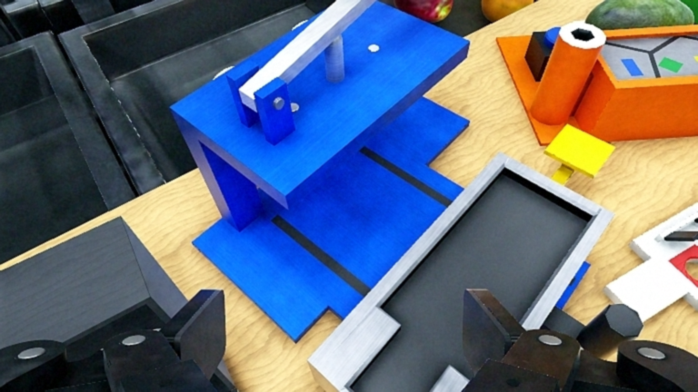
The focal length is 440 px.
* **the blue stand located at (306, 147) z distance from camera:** 23.6 cm
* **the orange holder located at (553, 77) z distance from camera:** 37.0 cm
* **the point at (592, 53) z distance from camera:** 34.3 cm
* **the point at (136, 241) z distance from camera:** 19.9 cm
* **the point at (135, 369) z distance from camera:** 8.5 cm
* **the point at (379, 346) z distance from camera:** 24.6 cm
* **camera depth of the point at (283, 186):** 22.1 cm
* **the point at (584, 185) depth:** 36.7 cm
